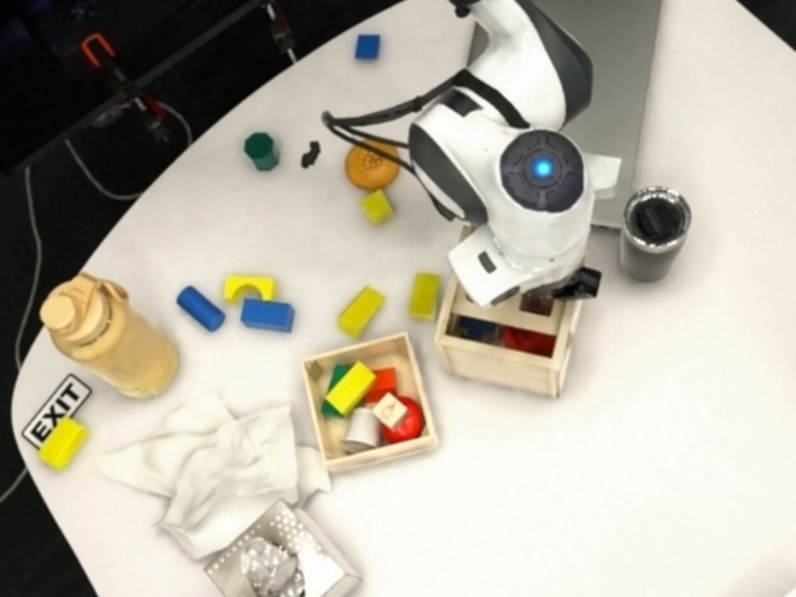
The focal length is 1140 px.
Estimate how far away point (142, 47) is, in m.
1.41
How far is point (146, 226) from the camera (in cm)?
150.1
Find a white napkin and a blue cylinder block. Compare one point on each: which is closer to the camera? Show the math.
White napkin: at (198, 519), depth ≈ 128.5 cm
Blue cylinder block: at (210, 316), depth ≈ 141.5 cm
Depths: 128.5 < 141.5
Closer: white napkin
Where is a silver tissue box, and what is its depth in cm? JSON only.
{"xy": [302, 577], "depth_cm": 120.3}
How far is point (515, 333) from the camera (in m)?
1.29
